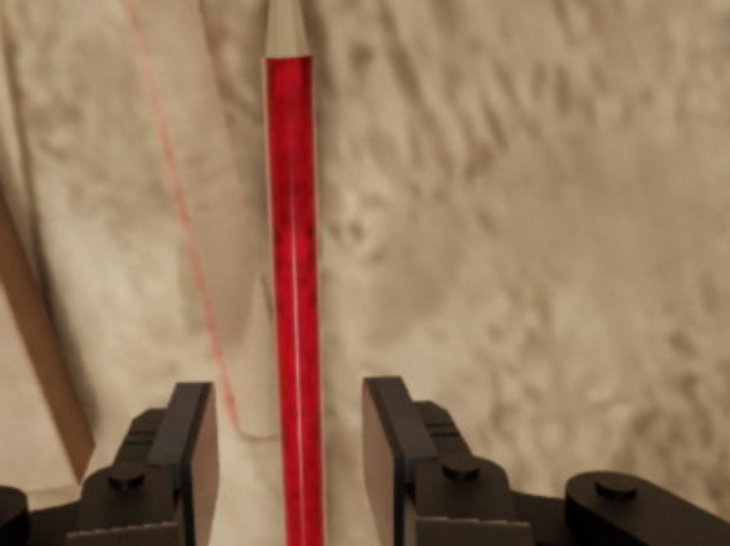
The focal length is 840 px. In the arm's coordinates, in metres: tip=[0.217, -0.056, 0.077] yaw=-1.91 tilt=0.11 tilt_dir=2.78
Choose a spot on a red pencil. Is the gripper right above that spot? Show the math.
Red pencil: at (295, 223)
Spot straight below the gripper: (288, 383)
Error right in the image: about 0.002 m
Error up in the image: about 0.035 m
Image right, in the arm's axes = (cos(yaw), sin(yaw)) = (cos(-1.91), sin(-1.91)) = (-0.333, -0.943)
Image up, in the arm's axes = (-sin(yaw), cos(yaw)) = (0.943, -0.333)
Move = error right * image right + error up * image up = 0.002 * (-0.333, -0.943) + 0.035 * (0.943, -0.333) = (0.032, -0.014) m
Goal = tip + move = (0.217, -0.056) + (0.032, -0.014) = (0.249, -0.070) m
Distance to move = sqrt(0.032^2 + (-0.014)^2) = 0.035 m
Lined up (within 0.02 m)? 0.035 >= 0.02, so no
